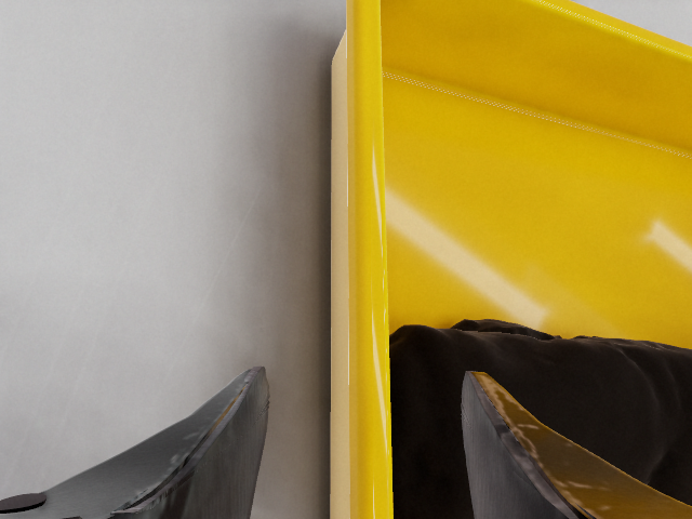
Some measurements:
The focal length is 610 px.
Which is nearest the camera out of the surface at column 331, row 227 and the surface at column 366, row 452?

The surface at column 366, row 452.

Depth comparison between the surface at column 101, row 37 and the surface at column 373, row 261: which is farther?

The surface at column 101, row 37.

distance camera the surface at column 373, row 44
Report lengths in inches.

8.8 inches.

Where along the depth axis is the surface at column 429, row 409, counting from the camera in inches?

7.9 inches.

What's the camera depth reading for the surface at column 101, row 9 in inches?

10.0 inches.

